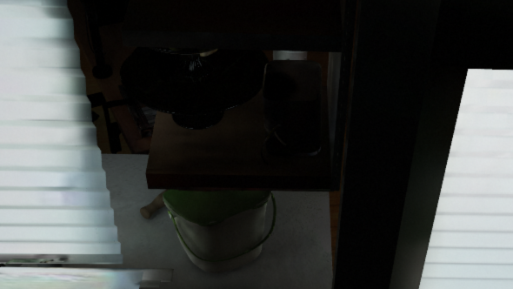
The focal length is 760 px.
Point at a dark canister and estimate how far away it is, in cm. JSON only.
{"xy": [289, 104], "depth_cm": 153.4}
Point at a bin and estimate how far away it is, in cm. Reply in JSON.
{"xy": [232, 239], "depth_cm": 198.3}
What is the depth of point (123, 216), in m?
2.195
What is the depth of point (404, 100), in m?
1.280
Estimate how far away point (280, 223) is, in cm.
221.3
